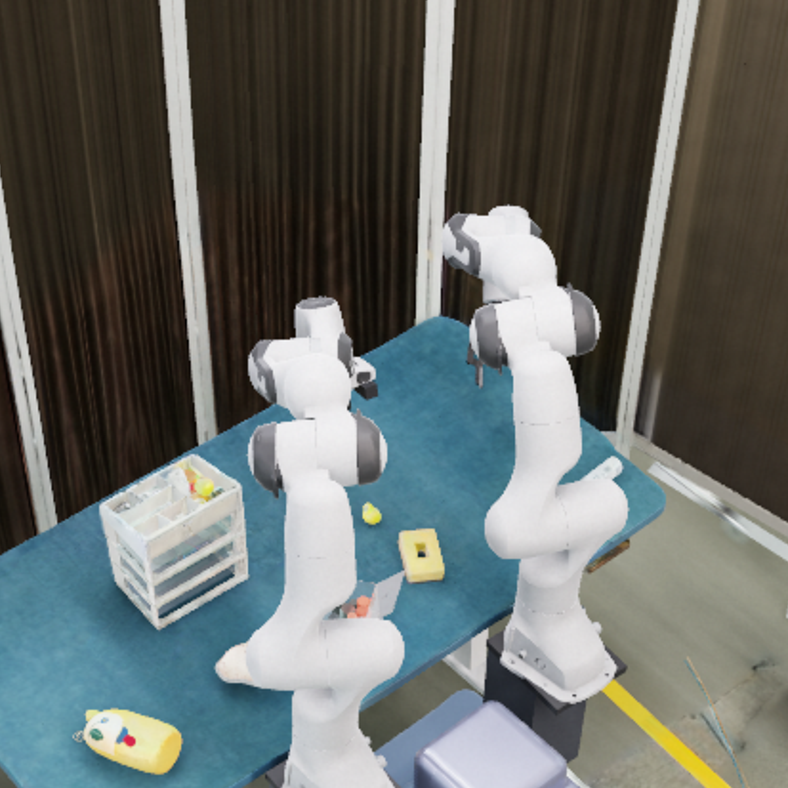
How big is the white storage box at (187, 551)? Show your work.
Physical size ≈ 25.7 cm
Endpoints: (147, 479), (213, 598)
Apparent size = √((213 − 147)² + (598 − 479)²) = 136 px
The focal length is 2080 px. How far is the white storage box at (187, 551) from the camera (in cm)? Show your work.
Distance = focal length × physical size / apparent size = 2080 × 25.7 / 136 = 393.1 cm
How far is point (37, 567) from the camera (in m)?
3.919
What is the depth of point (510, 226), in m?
3.821
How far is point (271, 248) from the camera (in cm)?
432.8
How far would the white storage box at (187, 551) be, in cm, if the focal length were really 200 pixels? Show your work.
Distance = focal length × physical size / apparent size = 200 × 25.7 / 136 = 37.8 cm
